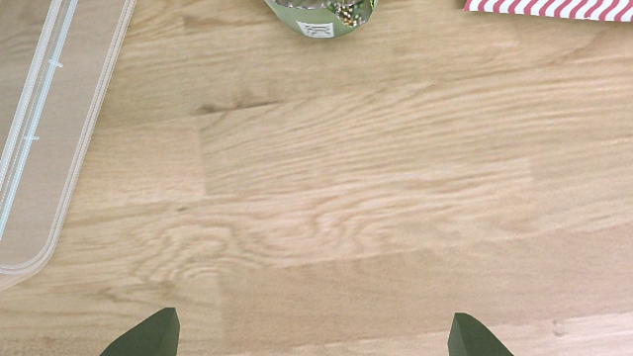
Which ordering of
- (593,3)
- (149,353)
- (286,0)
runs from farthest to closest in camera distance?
1. (593,3)
2. (286,0)
3. (149,353)

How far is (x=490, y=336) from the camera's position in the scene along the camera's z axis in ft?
0.395

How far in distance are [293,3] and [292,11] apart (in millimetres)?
24

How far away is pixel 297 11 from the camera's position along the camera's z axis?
0.213 m

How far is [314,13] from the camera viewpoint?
21.3 centimetres

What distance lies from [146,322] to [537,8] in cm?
25.8

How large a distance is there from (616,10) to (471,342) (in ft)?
0.760

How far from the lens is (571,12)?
257 millimetres

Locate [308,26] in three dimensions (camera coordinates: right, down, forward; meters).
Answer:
(-0.005, -0.082, 0.242)

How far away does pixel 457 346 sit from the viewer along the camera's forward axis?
126 millimetres

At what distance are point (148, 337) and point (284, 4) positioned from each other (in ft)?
0.466

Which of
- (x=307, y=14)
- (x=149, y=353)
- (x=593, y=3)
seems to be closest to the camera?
(x=149, y=353)

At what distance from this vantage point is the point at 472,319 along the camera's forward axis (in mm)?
128

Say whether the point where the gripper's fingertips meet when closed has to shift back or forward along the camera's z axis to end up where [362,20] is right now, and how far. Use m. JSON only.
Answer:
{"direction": "forward", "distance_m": 0.062}

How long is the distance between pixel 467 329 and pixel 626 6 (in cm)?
23.0

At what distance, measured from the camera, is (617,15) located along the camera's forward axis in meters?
0.256

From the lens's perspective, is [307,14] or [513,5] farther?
[513,5]

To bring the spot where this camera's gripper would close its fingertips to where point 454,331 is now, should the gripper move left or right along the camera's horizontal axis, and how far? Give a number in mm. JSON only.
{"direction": "right", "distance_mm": 41}

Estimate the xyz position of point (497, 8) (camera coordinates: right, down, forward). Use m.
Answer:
(0.106, -0.099, 0.262)

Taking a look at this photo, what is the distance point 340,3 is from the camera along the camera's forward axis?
0.630 ft

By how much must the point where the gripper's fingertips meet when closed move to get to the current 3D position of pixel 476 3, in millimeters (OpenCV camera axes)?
(93, -148, 123)

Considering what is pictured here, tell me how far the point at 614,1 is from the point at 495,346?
0.745ft

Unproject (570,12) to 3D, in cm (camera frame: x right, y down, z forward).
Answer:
(14.5, -9.5, 25.7)

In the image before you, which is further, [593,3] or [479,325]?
[593,3]

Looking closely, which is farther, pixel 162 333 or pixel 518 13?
pixel 518 13

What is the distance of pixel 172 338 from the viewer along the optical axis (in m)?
0.128

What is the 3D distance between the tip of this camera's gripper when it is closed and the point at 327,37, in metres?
0.185
